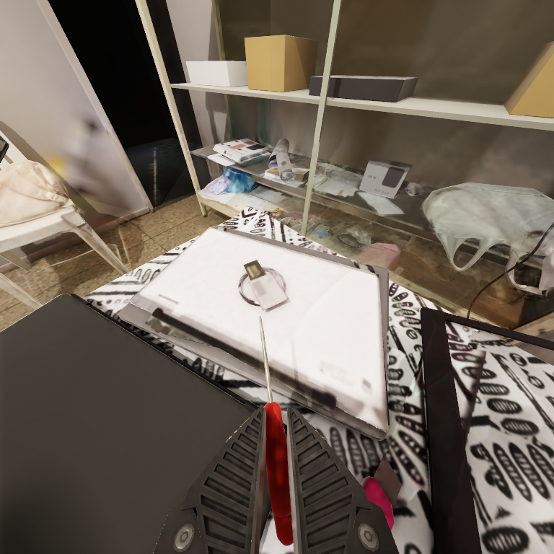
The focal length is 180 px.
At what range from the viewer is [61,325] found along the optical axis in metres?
0.21

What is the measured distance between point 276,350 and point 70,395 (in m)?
0.19

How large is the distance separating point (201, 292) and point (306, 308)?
5.66 inches

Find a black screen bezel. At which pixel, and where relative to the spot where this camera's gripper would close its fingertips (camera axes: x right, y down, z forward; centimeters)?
[452, 486], offset (13.7, 7.7, 4.1)

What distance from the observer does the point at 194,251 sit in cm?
30.8

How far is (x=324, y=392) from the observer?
176 millimetres

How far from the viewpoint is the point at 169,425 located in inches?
5.99

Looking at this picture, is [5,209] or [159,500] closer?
[159,500]

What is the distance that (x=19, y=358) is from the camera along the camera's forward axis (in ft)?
0.61

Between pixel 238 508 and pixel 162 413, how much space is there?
13.4cm

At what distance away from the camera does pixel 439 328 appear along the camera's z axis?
23.0 cm

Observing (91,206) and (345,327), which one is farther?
(91,206)

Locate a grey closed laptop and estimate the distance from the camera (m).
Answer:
(244, 370), 0.191 m

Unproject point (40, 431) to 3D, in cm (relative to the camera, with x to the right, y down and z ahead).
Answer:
(-19.1, 12.5, 14.8)

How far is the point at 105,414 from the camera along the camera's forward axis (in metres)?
0.16

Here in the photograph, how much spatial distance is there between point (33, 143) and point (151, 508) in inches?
68.93

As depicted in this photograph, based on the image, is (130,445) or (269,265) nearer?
(130,445)

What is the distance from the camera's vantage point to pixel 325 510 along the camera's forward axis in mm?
62

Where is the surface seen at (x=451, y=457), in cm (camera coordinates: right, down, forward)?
(14.7, 15.2, 15.4)

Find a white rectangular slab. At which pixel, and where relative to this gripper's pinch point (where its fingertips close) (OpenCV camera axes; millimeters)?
[332,310], offset (72, -43, 132)
